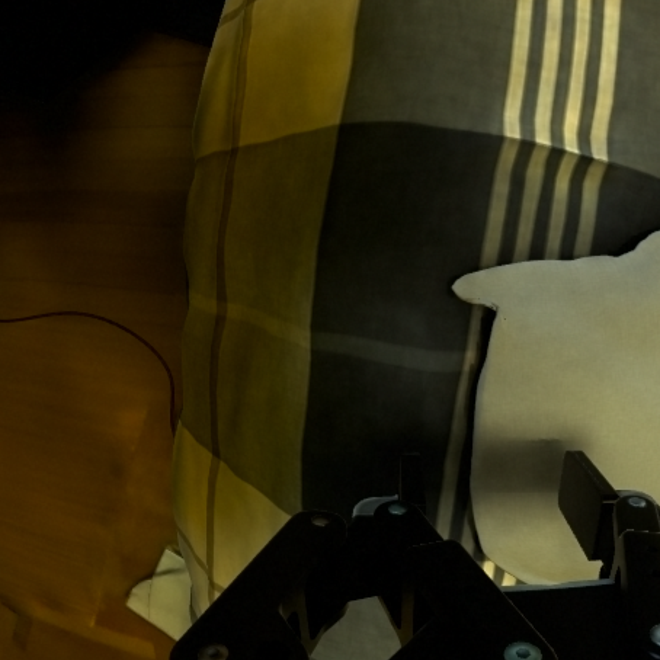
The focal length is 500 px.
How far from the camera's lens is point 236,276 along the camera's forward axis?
0.747 feet

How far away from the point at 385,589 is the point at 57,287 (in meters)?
0.940

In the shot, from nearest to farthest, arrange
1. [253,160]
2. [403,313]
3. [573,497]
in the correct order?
[573,497], [403,313], [253,160]

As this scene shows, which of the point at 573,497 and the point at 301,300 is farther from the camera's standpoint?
the point at 301,300

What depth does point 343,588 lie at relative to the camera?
0.108m

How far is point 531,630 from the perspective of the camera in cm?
6.4

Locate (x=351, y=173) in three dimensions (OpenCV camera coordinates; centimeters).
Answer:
(0.6, -5.4, 16.7)

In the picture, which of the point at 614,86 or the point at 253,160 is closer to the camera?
the point at 614,86

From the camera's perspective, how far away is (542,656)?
58 millimetres

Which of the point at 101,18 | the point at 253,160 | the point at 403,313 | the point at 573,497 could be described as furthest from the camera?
the point at 101,18

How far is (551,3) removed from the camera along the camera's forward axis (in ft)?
0.477

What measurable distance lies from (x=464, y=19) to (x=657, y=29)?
0.072 meters

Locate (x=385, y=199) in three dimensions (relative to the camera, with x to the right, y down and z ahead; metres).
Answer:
(0.018, -0.043, 0.164)

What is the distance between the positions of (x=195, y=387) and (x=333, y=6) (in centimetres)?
19.7

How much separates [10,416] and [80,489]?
22.3 cm

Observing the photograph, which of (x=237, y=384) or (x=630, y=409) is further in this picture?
(x=237, y=384)

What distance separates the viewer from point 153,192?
0.817 m

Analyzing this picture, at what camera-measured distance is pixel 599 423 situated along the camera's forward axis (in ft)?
0.519

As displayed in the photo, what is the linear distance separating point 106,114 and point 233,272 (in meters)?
0.776

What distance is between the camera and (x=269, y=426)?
0.676 ft

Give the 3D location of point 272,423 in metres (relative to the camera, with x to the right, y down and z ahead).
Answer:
(-0.024, 0.038, 0.204)

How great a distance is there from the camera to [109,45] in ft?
2.514

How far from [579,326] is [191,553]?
0.266 m
